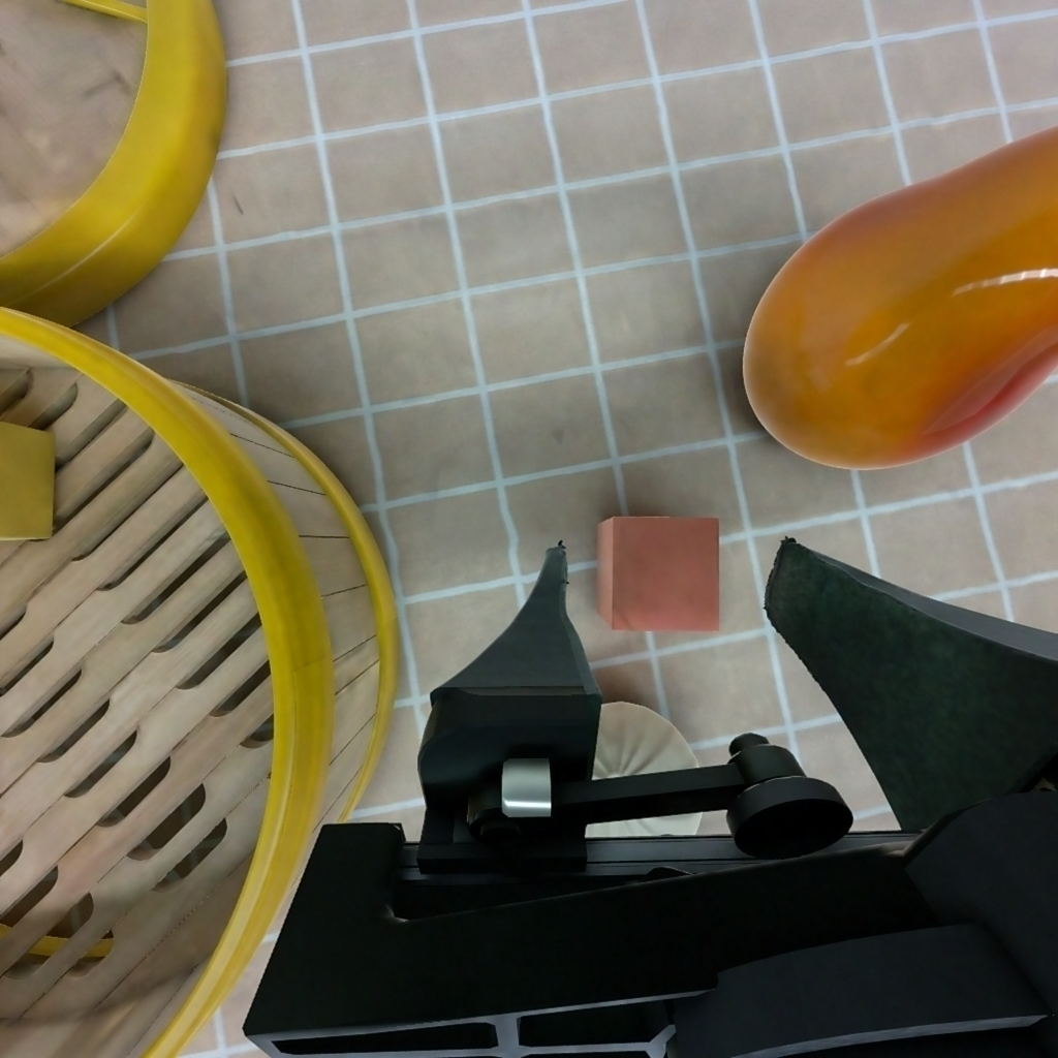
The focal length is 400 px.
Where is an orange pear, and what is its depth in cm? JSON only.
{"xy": [943, 270], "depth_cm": 9.1}
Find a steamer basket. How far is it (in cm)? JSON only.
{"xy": [302, 640], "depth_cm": 9.7}
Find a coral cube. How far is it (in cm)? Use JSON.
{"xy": [641, 555], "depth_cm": 12.6}
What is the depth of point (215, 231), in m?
0.16
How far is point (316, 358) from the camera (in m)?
0.16
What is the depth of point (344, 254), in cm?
16.3
